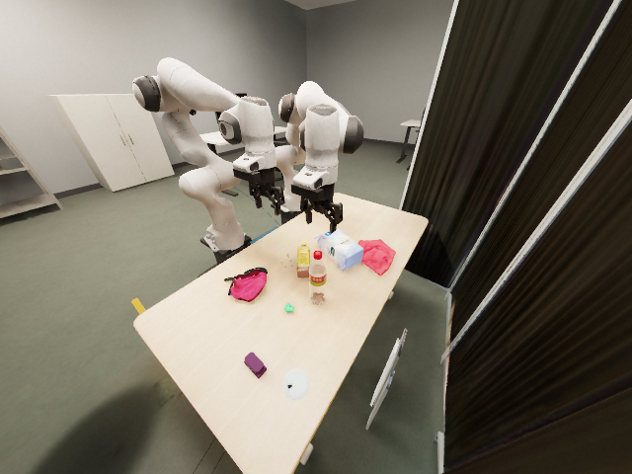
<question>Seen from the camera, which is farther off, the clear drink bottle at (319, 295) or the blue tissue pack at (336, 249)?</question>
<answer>The blue tissue pack</answer>
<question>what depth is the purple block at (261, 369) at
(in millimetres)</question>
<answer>582mm</answer>
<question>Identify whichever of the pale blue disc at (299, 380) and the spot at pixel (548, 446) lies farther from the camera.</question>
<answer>The pale blue disc at (299, 380)</answer>
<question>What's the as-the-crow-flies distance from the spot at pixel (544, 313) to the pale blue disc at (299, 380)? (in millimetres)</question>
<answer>655mm</answer>
